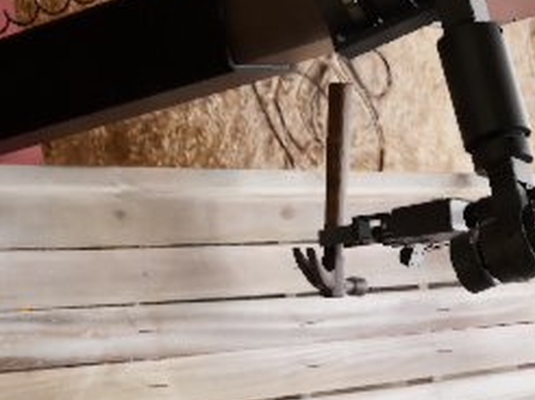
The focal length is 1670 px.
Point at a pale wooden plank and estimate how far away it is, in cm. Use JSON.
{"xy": [185, 390], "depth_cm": 215.3}
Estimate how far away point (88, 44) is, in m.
2.550
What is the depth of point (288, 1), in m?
2.341
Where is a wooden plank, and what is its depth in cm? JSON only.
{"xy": [35, 281], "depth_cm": 196.8}
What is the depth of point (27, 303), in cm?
195.3
